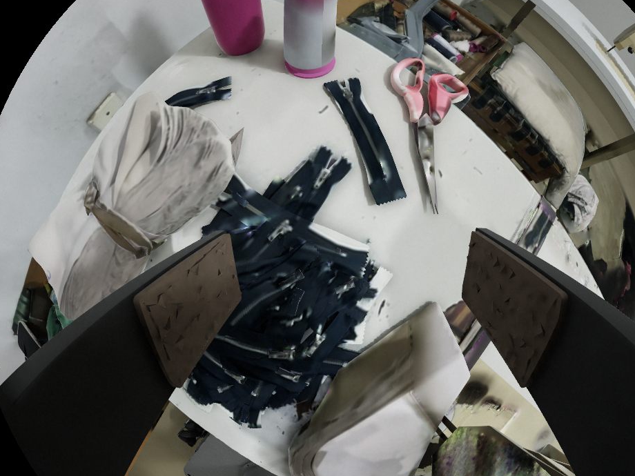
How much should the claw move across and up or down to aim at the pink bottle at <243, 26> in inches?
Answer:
left 4.9 inches, up 8.3 inches
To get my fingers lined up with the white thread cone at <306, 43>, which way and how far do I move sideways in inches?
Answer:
left 1.8 inches
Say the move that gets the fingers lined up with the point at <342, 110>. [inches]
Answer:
left 0.5 inches, up 3.7 inches
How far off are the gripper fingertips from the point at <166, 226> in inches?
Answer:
7.7 inches
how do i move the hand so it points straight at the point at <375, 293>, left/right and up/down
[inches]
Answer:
right 0.9 inches, down 3.4 inches
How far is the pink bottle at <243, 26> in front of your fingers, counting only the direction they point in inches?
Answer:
7.9 inches
